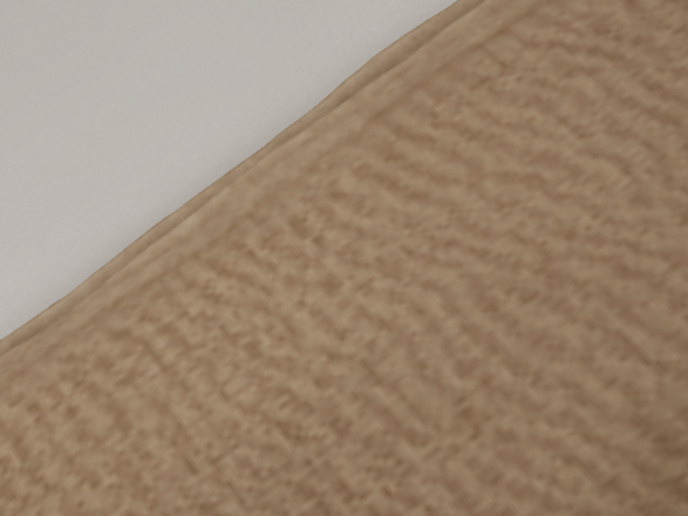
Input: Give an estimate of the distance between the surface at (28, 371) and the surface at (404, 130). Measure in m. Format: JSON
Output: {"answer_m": 0.109}
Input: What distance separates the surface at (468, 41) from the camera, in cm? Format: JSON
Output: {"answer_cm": 31.5}
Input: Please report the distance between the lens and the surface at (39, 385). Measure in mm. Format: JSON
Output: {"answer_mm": 288}
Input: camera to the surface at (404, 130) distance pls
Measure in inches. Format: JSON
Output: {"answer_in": 12.1}
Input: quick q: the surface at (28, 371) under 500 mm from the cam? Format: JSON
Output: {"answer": true}
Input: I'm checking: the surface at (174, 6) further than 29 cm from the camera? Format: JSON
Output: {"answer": true}
